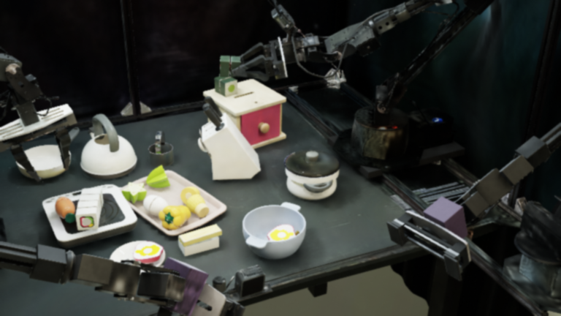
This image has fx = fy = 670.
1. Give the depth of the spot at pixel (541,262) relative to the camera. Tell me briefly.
3.6 ft, roughly.
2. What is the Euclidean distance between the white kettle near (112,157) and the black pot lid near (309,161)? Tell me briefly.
roughly 1.4 ft
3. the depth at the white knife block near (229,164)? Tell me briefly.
The depth is 4.8 ft.
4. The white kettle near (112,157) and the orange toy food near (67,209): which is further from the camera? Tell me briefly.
The white kettle, by depth.
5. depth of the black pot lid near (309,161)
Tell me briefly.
4.7 ft.
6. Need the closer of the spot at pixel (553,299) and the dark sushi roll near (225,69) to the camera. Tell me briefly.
Looks like the spot at pixel (553,299).
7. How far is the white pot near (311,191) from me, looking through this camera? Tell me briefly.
4.6 ft.
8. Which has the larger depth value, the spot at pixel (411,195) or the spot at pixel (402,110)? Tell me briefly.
Looks like the spot at pixel (402,110).
